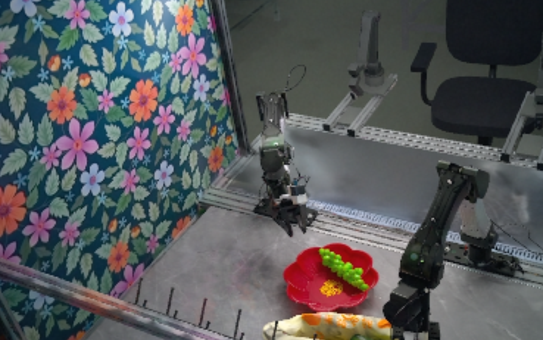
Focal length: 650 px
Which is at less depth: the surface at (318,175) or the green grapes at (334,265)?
The green grapes at (334,265).
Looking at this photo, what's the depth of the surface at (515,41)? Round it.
~3.0 m.
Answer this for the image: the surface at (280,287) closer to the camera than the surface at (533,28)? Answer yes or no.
Yes.
